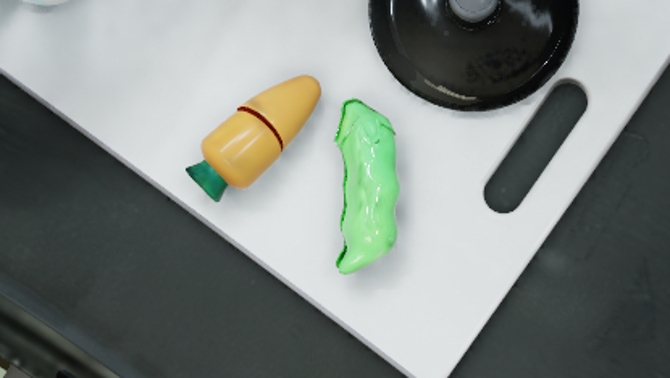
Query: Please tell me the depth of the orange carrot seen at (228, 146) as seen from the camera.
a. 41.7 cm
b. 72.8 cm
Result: a
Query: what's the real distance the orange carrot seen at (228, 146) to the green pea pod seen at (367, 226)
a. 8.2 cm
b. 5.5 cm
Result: a
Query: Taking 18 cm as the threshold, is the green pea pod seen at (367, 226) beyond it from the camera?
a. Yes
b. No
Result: a
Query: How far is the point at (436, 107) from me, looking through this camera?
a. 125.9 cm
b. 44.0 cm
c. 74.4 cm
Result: b
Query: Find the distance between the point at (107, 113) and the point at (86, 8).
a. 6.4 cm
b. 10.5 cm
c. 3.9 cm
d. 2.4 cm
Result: a
